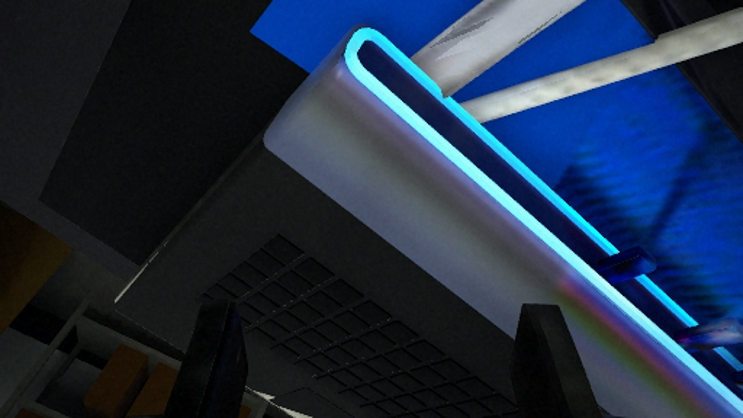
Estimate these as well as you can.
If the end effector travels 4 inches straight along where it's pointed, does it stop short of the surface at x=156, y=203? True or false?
true

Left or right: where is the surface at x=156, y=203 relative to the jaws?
left

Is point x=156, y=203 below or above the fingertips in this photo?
above

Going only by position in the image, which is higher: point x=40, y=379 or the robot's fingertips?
the robot's fingertips

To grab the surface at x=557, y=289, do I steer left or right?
right

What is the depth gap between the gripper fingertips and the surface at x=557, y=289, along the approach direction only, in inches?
3.4 inches

